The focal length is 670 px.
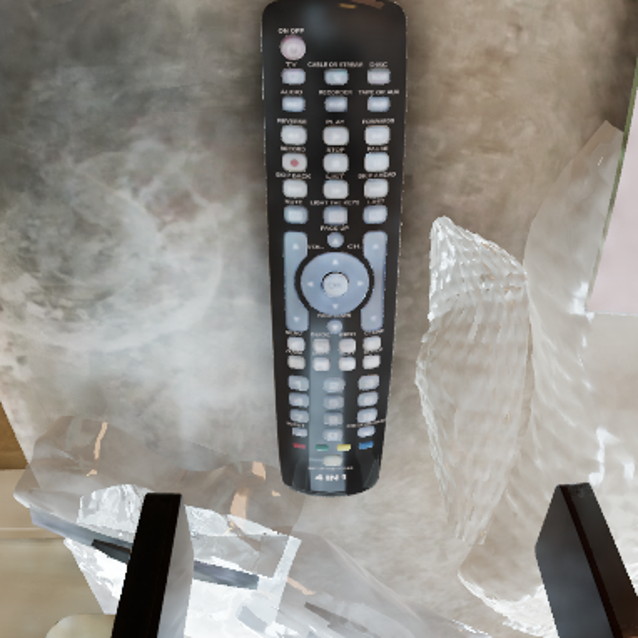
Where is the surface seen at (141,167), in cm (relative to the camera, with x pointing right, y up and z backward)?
(-6.8, 5.8, -24.4)

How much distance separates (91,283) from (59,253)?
0.73 inches

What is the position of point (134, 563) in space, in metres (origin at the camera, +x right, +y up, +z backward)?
(-0.030, -0.041, -0.102)

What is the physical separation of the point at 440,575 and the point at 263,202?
0.827 feet

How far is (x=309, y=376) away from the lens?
0.868 feet

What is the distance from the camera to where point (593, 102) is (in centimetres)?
23.6

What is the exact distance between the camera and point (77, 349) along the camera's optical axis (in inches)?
11.23

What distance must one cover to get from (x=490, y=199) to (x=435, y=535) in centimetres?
19.6

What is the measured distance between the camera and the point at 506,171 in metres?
0.250

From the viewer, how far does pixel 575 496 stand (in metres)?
0.115

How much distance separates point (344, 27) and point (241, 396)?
0.169 m

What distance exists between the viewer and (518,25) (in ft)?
0.724

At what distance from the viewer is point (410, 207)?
0.257 metres

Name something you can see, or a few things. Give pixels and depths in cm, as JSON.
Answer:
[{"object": "black remote control", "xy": [338, 84], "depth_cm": 21.2}, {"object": "bubble wrap", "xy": [486, 331], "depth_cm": 25.7}]

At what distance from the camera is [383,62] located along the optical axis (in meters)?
0.211
